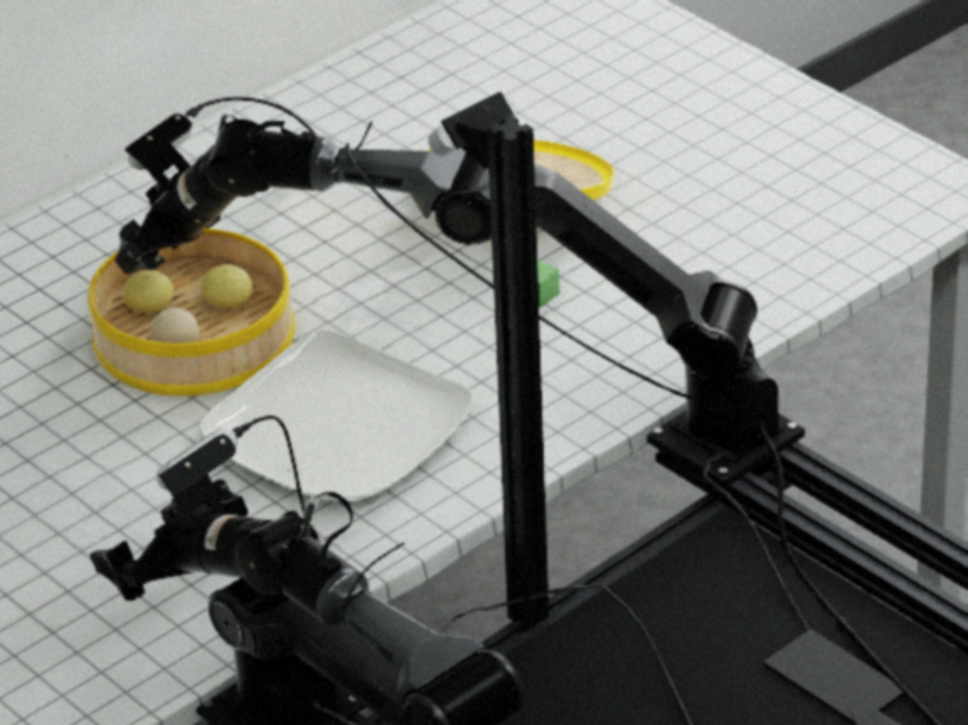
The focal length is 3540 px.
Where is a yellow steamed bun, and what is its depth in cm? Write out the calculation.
Pixel: (223, 280)
Edges: (200, 285), (252, 285)
Span in the image = 252 - 200 = 52 px
True span: about 5.7 cm
Distance from the camera = focal length * true span / span in the image = 3540 * 5.7 / 52 = 388.0 cm
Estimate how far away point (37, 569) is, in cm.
356.4
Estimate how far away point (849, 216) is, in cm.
398.1
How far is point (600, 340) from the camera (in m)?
3.820
